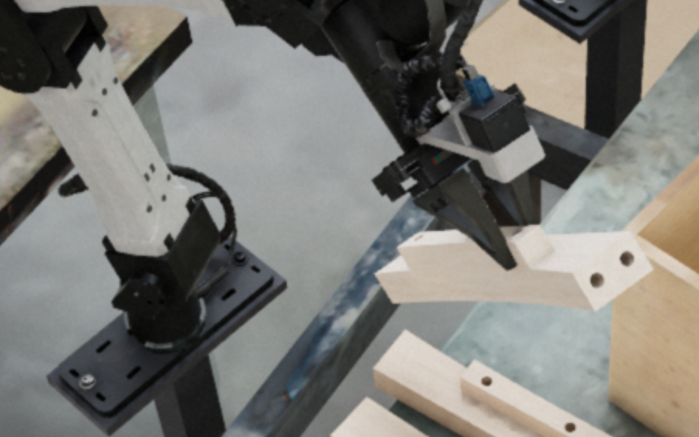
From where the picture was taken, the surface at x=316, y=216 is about 2.78 m away.
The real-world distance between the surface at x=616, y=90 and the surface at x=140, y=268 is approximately 0.67 m.
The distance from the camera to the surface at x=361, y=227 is 2.76 m.
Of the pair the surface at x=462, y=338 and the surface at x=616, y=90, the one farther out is the surface at x=616, y=90.
